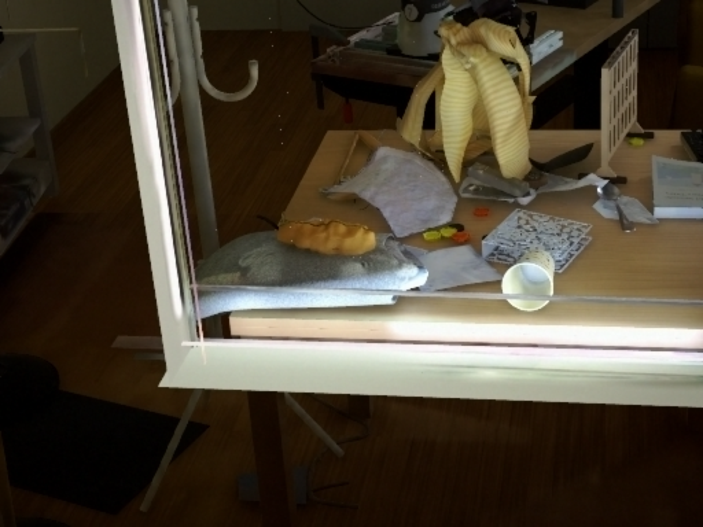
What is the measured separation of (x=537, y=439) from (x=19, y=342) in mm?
1533

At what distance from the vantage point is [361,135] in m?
3.04

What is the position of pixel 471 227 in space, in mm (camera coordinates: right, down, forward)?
(230, -70, 2591)

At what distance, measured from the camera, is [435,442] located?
326.1 cm

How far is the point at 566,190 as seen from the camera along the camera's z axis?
271.8 centimetres

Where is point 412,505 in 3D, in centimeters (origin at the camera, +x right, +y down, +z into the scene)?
(13.7, 54.4, 304.2)

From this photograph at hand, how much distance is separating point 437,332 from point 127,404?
1464 mm

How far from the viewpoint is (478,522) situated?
9.750ft

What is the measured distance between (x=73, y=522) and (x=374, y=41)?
4.754 ft

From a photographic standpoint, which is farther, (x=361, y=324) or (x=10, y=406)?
(x=10, y=406)

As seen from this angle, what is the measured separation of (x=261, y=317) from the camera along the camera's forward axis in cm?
231.9

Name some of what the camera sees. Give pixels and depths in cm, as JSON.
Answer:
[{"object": "white rose pattern box", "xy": [488, 249], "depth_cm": 246.9}, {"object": "yellow striped cloth", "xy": [478, 81], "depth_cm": 257.3}, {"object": "white coat stand", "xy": [176, 33], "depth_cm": 274.6}]

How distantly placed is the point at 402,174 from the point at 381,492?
79.1 centimetres

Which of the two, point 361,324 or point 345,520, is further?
point 345,520

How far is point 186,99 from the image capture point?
281.2 cm

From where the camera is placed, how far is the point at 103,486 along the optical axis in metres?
3.18

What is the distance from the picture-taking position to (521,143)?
103.02 inches

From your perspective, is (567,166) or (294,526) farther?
(567,166)
